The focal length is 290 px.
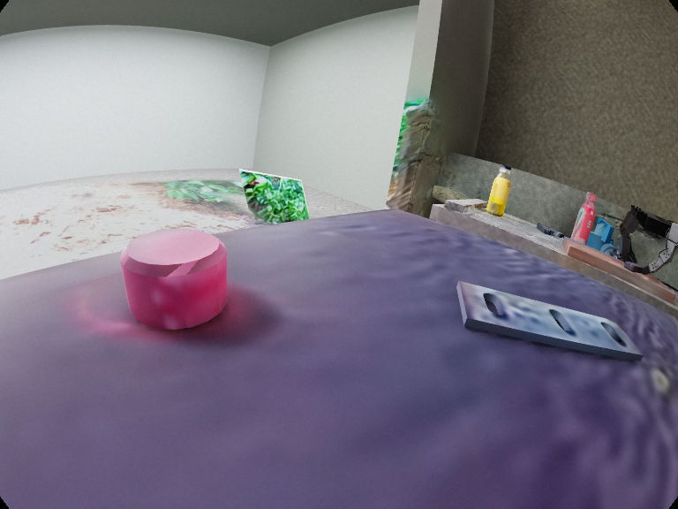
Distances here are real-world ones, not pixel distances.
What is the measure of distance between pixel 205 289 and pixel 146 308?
1.6 centimetres

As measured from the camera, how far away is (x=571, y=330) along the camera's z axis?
7.9cm

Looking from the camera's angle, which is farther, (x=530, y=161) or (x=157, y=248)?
(x=530, y=161)

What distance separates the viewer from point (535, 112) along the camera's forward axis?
1.352 meters

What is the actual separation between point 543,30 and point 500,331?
7.285ft

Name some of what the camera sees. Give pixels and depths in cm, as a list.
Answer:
- slotted metal plate (596, 339): 7.4 cm
- pink bottle cap (190, 288): 6.0 cm
- red capped bottle (584, 229): 63.5 cm
- yellow oil bottle (493, 205): 77.7 cm
- reddish wooden board (583, 251): 47.3 cm

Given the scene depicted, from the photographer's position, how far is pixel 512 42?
1.309 metres

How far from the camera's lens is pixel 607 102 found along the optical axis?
97.5 centimetres

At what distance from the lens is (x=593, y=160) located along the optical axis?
114.4cm

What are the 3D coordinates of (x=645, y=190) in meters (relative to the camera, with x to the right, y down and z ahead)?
(1.730, -0.361, 0.918)

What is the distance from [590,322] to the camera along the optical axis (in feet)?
0.282

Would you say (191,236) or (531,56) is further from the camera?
(531,56)

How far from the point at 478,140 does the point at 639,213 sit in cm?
146.9

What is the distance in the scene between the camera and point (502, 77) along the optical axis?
1.443 meters

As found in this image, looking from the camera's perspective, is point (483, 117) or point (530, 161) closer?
point (530, 161)

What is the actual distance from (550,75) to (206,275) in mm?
2098

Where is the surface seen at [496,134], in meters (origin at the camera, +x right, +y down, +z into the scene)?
(1.041, -0.790, 1.586)

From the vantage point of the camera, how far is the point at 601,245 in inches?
29.47
